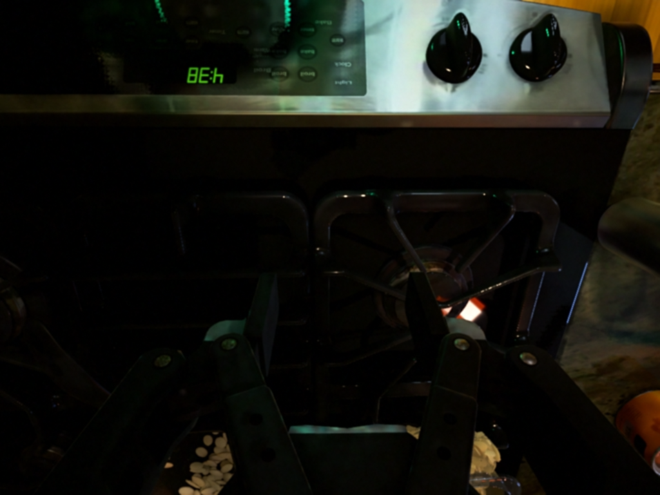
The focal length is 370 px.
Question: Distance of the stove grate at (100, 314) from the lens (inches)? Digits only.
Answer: 13.6

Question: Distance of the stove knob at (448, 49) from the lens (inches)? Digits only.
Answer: 12.3

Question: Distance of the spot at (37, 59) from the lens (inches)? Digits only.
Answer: 12.0

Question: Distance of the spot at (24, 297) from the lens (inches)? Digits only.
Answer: 14.6

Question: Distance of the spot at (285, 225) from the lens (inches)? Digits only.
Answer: 14.1

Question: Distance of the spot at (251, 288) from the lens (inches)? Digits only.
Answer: 15.2

